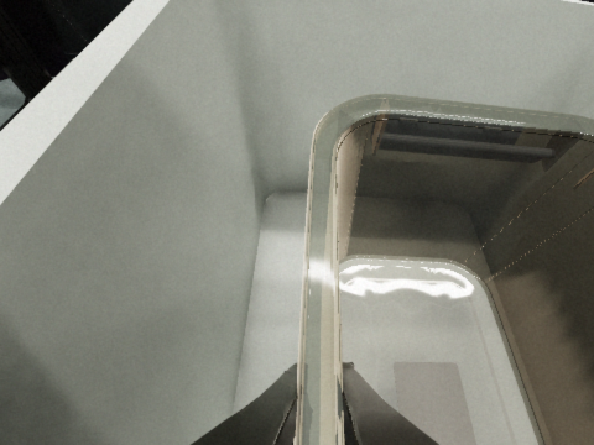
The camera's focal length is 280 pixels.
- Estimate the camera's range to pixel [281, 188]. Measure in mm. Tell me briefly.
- 284 mm.
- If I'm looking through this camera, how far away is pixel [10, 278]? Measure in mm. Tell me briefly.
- I'd estimate 59 mm.
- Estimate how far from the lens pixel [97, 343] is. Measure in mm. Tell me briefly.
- The camera is 78 mm from pixel [97, 343].
